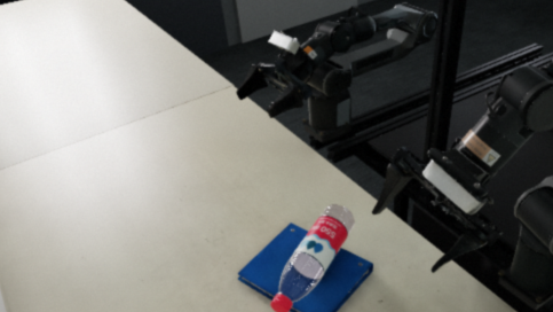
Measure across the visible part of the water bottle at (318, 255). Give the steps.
Actual size ≈ 6.1 cm
Edges: (300, 243), (330, 263)
Size in the image = √((330 - 300)² + (263 - 243)²) = 36 px
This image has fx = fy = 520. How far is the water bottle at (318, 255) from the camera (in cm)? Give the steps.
Depth = focal length · actual size / size in the image = 520 · 6.1 / 36 = 88.1 cm
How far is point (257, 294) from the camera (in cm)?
90.5
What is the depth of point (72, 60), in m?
1.702
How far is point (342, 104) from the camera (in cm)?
117.7
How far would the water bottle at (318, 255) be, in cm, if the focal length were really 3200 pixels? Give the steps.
Depth = focal length · actual size / size in the image = 3200 · 6.1 / 36 = 542.2 cm
